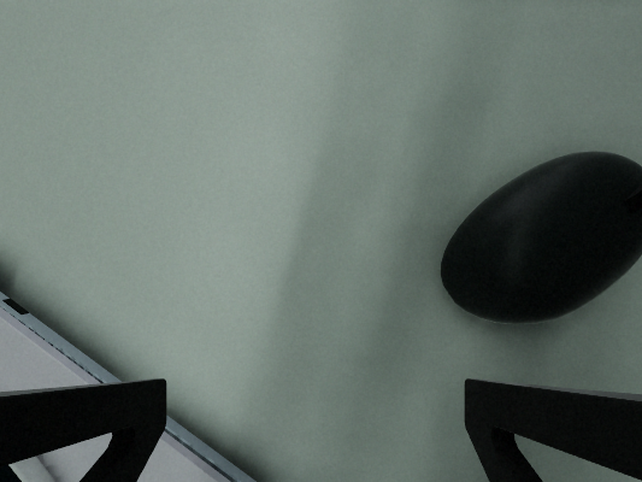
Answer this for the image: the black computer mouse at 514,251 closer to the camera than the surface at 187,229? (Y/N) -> Y.
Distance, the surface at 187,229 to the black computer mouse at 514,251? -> Best guess: 14.8 centimeters.
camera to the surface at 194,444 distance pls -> Roughly 14.5 centimeters.
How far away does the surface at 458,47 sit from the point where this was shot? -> The depth is 14.9 centimeters.
